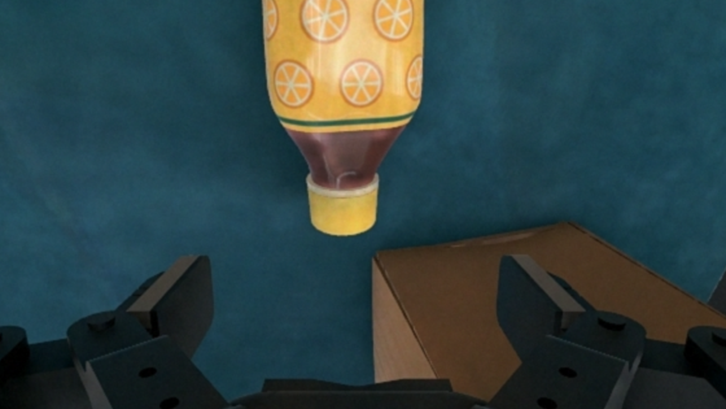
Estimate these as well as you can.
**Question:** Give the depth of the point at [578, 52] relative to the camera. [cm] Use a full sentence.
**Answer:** The point at [578, 52] is at a depth of 23.8 centimeters.

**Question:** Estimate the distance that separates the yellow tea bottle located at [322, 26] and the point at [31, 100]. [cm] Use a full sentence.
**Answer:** Going straight from the yellow tea bottle located at [322, 26] to the point at [31, 100] covers 13.1 centimeters.

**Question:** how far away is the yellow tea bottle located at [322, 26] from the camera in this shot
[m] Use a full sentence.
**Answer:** The yellow tea bottle located at [322, 26] appears at a camera distance of 0.148 meters.

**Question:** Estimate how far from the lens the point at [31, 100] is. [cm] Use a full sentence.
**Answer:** The point at [31, 100] sits 18.8 centimeters from the camera.

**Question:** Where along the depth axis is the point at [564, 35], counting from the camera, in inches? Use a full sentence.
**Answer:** From the lens, the point at [564, 35] is about 9.1 inches away.

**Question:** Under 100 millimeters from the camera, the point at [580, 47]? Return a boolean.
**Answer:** false

